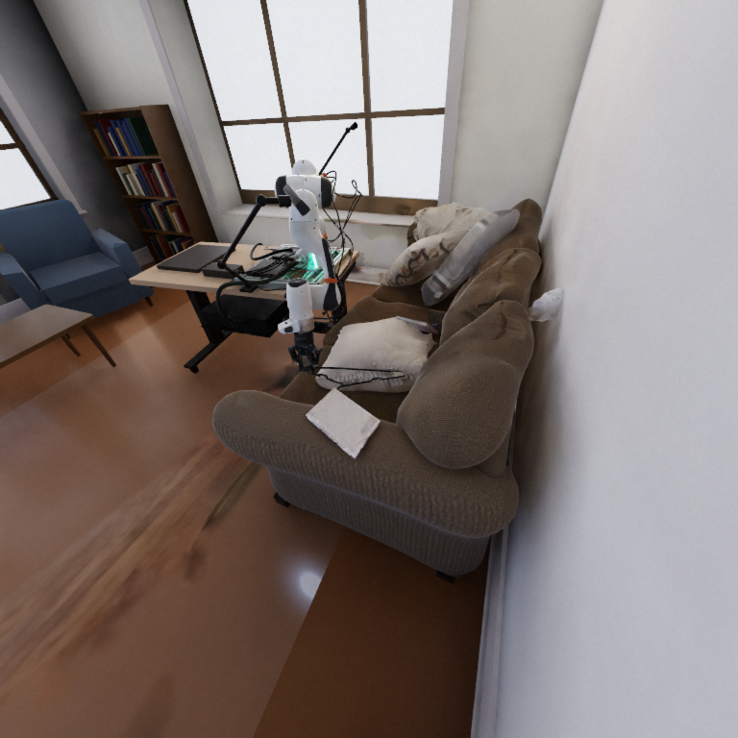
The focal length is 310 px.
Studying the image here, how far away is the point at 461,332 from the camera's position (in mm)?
1064

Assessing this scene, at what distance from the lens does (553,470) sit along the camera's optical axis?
30.83 inches

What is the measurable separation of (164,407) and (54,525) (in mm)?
746

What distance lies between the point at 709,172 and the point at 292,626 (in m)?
1.56

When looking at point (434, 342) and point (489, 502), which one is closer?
point (489, 502)

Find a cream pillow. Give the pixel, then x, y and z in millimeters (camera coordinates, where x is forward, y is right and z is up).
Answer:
[421,267], at (1822, 303, 587)

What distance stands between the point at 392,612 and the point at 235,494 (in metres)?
0.88

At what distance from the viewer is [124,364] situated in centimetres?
240.1

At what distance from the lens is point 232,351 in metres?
2.45

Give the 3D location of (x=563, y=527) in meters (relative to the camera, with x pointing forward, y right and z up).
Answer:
(0.642, 0.397, -0.323)

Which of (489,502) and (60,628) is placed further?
(60,628)

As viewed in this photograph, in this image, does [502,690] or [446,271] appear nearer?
[502,690]

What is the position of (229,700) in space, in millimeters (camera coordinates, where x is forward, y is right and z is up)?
(1001, -445, -1054)

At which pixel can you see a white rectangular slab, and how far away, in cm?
[334,424], 85.3 cm

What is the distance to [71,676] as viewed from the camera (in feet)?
3.50

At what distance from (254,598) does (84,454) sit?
4.468ft

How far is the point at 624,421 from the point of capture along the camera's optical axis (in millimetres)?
489

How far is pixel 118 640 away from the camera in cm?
113.3

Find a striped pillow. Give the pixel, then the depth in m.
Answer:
(433, 286), 1.795 m

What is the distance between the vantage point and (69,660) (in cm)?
109.8
